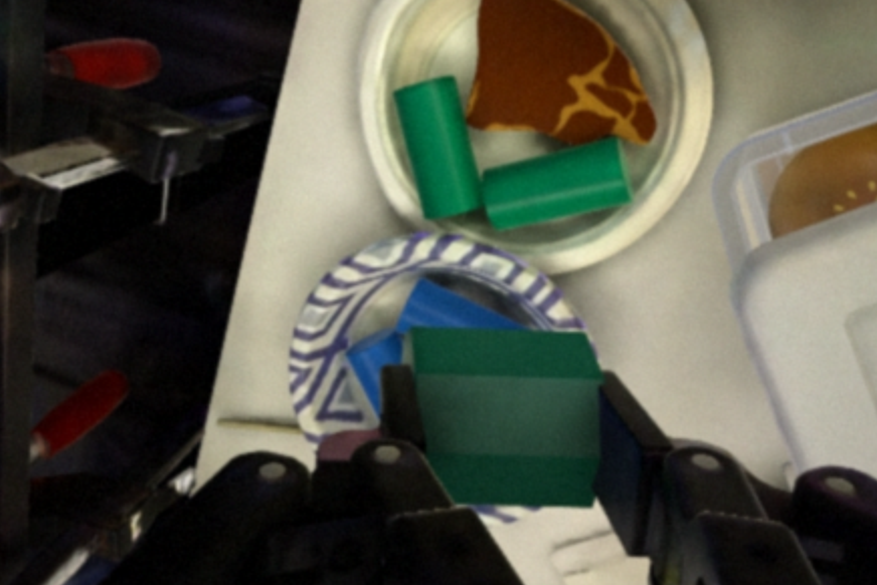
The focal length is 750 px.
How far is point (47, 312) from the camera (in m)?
1.450
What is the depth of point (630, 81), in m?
0.310
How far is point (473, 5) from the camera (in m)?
0.333
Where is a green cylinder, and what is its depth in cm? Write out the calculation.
Location: (538, 202)
Edge pixels: (482, 199), (629, 168)
Size in pixels = √((629 - 482)² + (199 - 168)²) = 150 px
Real size ≈ 6.2 cm
Depth = focal length × real size / size in pixels = 750 × 6.2 / 150 = 31.0 cm
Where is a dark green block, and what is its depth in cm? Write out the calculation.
Location: (513, 411)
Edge pixels: (498, 504), (504, 329)
Size in pixels = √((504 - 498)² + (504 - 329)²) = 175 px
Real size ≈ 3.7 cm
Depth = focal length × real size / size in pixels = 750 × 3.7 / 175 = 15.9 cm
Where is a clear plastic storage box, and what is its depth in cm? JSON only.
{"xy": [739, 224], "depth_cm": 22.1}
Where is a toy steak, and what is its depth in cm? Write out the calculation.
Location: (582, 101)
Edge pixels: (479, 51), (639, 78)
Size in pixels = √((639 - 479)² + (78 - 51)²) = 162 px
Real size ≈ 6.7 cm
Depth = focal length × real size / size in pixels = 750 × 6.7 / 162 = 31.0 cm
